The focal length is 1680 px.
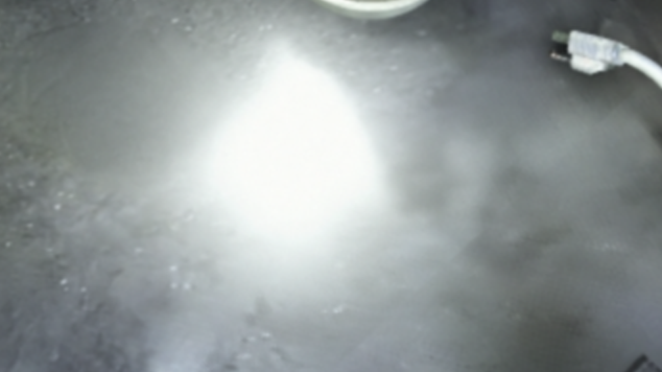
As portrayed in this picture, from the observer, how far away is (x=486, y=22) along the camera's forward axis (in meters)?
1.145

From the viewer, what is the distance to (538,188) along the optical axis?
1102 millimetres

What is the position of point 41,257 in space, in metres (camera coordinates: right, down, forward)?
(-0.183, 0.045, 1.078)

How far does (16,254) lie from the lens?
3.538 feet

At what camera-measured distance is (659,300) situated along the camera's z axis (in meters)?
1.076

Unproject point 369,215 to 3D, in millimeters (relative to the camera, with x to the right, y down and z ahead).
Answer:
(25, 19, 1093)

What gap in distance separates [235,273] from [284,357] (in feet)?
0.210

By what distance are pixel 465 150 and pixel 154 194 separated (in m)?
0.205

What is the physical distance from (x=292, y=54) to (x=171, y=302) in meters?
0.189

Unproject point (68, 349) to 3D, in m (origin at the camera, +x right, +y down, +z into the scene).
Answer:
(-0.162, 0.102, 1.057)

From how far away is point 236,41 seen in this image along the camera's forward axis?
1136mm

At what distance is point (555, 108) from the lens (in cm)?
112.3

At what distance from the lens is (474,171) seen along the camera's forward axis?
110.5cm

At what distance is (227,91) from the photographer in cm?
112.2

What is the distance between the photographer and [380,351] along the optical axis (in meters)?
1.060
